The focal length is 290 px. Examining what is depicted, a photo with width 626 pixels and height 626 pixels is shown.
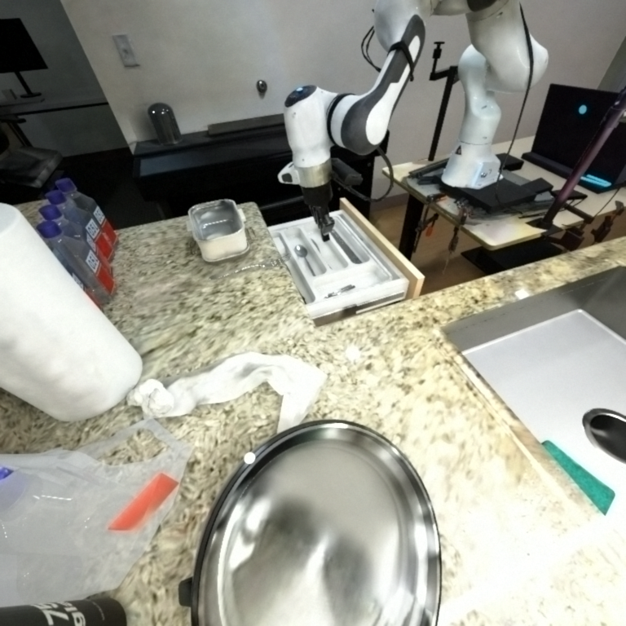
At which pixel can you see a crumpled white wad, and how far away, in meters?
[148, 394], 0.435 meters

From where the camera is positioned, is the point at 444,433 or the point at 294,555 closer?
the point at 294,555

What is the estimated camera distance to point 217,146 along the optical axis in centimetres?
156.7

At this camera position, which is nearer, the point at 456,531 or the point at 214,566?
the point at 214,566

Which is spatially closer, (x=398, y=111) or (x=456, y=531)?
(x=456, y=531)

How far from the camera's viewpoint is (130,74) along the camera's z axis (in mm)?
1443

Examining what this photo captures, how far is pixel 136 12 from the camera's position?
131.4 centimetres

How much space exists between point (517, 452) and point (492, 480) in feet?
0.187

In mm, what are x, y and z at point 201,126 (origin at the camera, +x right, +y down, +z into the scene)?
(-656, -1099, 1688)

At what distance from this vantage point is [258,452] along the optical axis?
0.259 m

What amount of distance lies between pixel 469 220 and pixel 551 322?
0.447 m

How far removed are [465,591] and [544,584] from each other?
0.271ft

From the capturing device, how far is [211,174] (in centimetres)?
149.5

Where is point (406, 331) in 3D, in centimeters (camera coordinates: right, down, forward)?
(17.4, 3.4, 53.4)

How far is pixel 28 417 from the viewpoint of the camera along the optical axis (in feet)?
1.443

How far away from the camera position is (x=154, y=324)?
575 millimetres

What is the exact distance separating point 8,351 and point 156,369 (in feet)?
0.655

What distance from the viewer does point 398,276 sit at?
0.744 meters

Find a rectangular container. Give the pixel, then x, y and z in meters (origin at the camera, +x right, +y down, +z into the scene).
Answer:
(212,226), at (-0.280, -0.242, 0.797)
